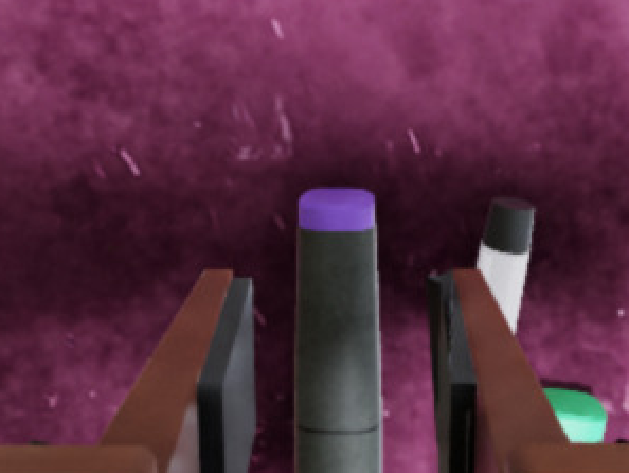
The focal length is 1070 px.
Which has the larger depth value, the point at (339, 225) or the point at (225, 289)? the point at (339, 225)
Depth order question: does the point at (350, 412) come after the point at (513, 416) going away from the camera? Return a boolean. true
How far is the point at (225, 289) to the point at (339, 225)? roughly 33 mm
Distance from camera: which is greater, the point at (479, 450) or the point at (437, 380)? the point at (437, 380)
